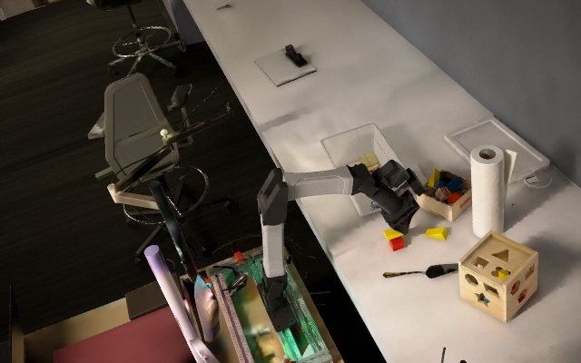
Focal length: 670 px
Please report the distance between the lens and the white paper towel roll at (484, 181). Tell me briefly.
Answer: Around 179 cm.
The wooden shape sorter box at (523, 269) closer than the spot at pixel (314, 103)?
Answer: Yes
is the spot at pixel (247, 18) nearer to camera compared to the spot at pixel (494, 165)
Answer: No
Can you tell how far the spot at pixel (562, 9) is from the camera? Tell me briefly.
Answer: 177 cm from the camera.
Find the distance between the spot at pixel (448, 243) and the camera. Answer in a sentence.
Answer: The camera is 194 cm from the spot at pixel (448, 243).
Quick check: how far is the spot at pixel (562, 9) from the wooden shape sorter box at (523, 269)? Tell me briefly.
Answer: About 70 cm apart.
